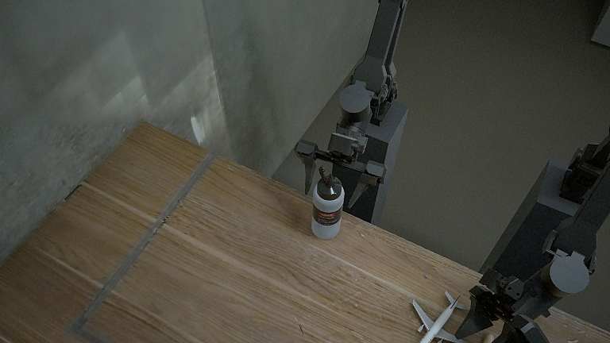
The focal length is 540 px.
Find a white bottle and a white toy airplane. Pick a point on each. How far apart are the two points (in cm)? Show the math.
White bottle: at (329, 218), depth ~ 107.7 cm
White toy airplane: at (434, 332), depth ~ 101.3 cm
Offset in the image plane ~ 28.5 cm
Depth offset = 107.7 - 101.3 = 6.4 cm
Straight-line distance = sqrt(offset in the image plane**2 + depth offset**2) = sqrt(28.5**2 + 6.4**2) = 29.2 cm
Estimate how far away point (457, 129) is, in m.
2.485
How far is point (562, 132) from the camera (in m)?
2.487
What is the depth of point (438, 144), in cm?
243.4
